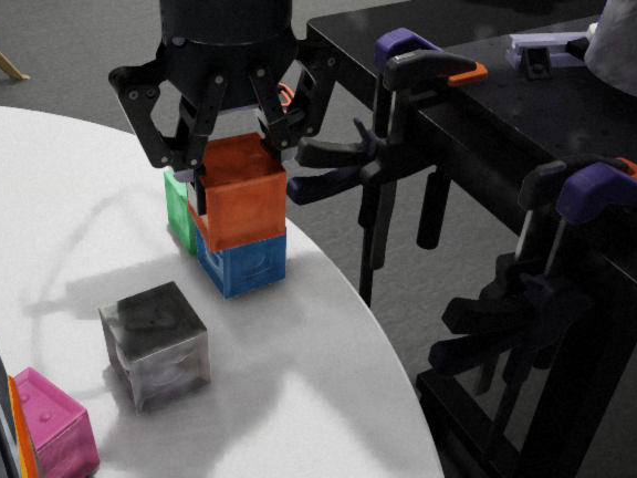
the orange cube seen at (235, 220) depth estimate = 47.1 cm
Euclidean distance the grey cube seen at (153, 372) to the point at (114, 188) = 26.0 cm
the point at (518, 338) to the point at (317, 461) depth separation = 8.5 cm
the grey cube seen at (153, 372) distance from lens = 46.3 cm
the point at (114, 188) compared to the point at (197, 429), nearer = the point at (197, 429)
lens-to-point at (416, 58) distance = 60.9 cm
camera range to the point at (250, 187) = 45.9 cm
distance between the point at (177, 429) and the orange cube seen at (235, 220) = 14.0 cm
